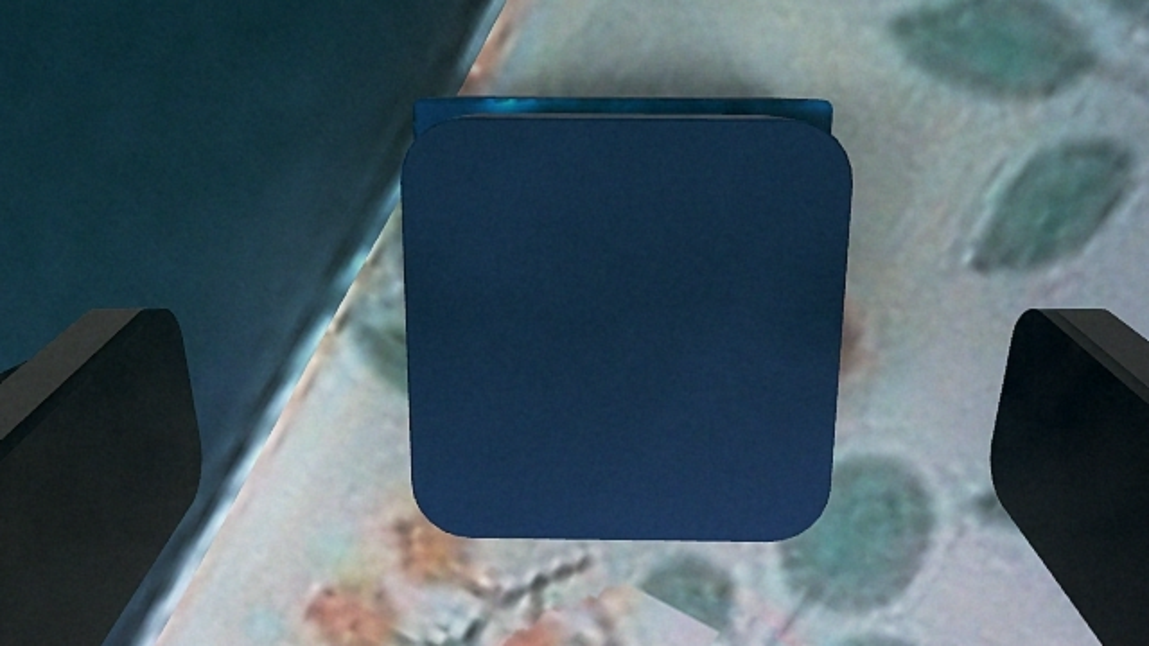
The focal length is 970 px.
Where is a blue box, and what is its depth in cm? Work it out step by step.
Pixel: (539, 313)
Edge pixels: (624, 539), (627, 96)
Apparent span = √((627 - 624)² + (539 - 96)²) = 443 px
Real span ≈ 6.4 cm
Depth = focal length · real span / apparent span = 970 · 6.4 / 443 = 14.0 cm
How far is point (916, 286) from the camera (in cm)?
18.8
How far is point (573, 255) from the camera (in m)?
0.126
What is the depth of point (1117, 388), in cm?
8.0
